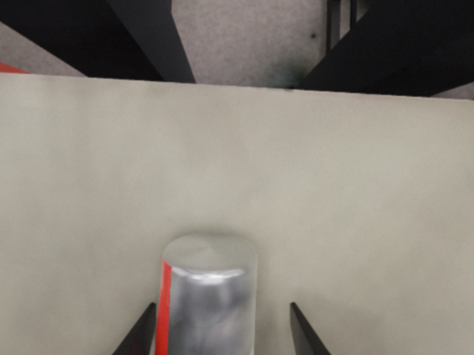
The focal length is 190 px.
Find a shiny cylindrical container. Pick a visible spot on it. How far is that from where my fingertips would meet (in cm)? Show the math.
Where the fingertips would meet: at (223, 311), depth ≈ 10.6 cm
Shiny cylindrical container: at (210, 273), depth ≈ 8.0 cm
Forward = object depth − fingertip depth = 8.0 − 10.6 = -2.6 cm
Right of the fingertips ≈ -0.5 cm
Down from the fingertips ≈ -3.8 cm
Distance = √(forward² + right² + down²) = √((-2.6)² + (-0.5)² + (-3.8)²) = 4.6 cm
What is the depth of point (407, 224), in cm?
12.9
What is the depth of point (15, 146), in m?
0.13
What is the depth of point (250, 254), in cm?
9.7
